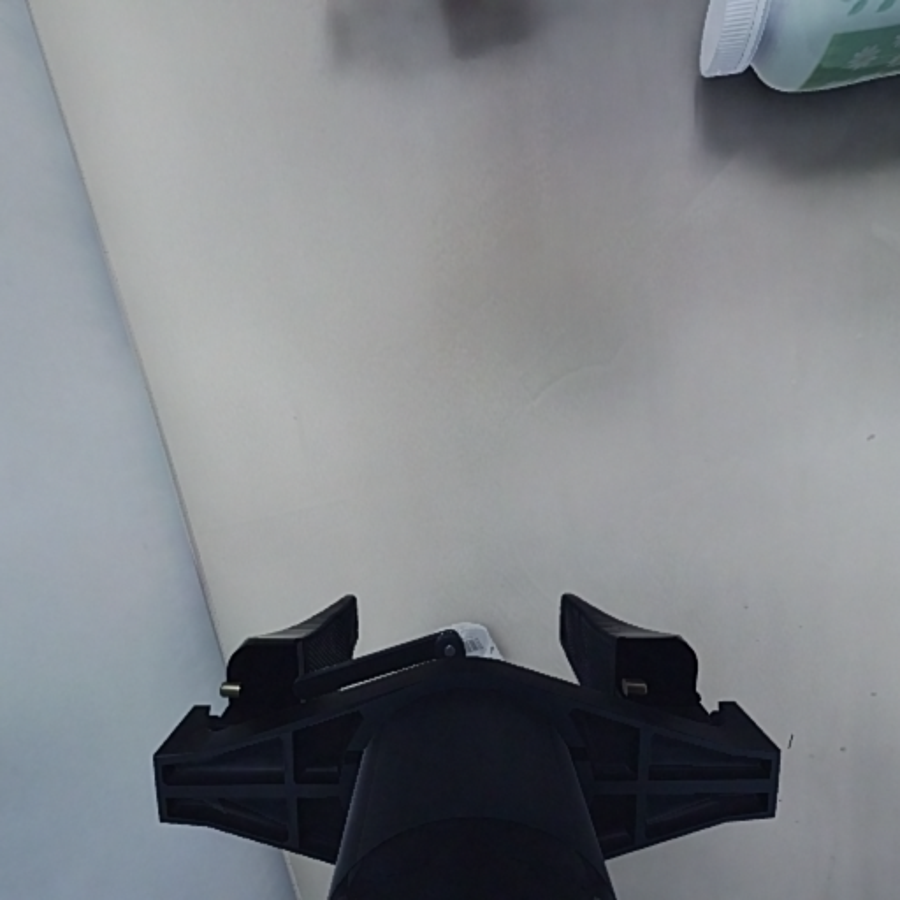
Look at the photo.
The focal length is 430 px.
Question: Along the tool's pointing axis, how far past the tip is the point at (786, 721)?
Answer: 9.6 cm ahead.

Question: what sideways move puts the gripper in line with the point at (777, 354)?
Answer: My estimate is 19.8 cm right.

Question: What's the fingertip-to-target distance if the target is the point at (359, 575)?
Answer: Approximately 18.7 cm.

Question: How far forward must the end effector still travel before its fingertips come level with the point at (777, 354)?
Answer: Around 8.0 cm to go.

Question: Would the gripper have to move left or right to meet the point at (786, 721)?
Answer: My answer: right.

Question: The point at (777, 354): how far above or below the gripper axis, as the wrist camera sees it?
Answer: 12.9 cm up.

